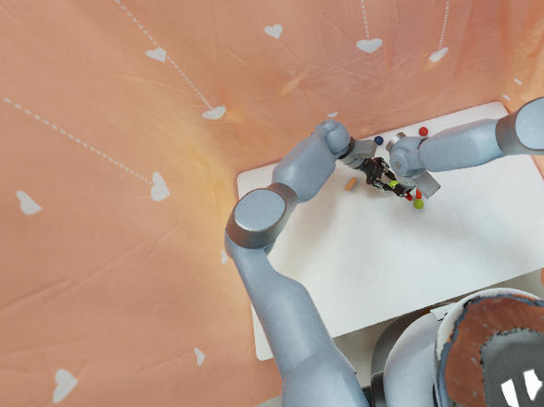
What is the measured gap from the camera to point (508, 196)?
945 mm

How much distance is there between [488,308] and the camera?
0.246 meters

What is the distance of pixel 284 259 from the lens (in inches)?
45.54

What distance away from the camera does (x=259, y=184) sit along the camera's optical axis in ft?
4.205

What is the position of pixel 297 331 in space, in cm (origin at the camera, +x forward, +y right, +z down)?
(57.6, 5.0, 19.6)

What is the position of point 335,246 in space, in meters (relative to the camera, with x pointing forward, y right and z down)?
(1.109, 0.205, 0.139)

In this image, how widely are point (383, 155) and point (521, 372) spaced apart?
1.013m

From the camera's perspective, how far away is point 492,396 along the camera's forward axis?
0.209m

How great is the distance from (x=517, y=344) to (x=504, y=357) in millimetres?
13

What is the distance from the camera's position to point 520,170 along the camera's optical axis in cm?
95.4

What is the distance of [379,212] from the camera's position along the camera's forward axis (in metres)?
1.091

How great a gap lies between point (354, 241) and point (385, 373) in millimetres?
613

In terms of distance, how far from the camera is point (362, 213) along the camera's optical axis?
1111mm

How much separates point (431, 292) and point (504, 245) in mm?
264

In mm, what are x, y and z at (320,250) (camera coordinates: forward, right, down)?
(1123, 162, 150)

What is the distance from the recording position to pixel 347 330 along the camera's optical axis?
101.4 cm
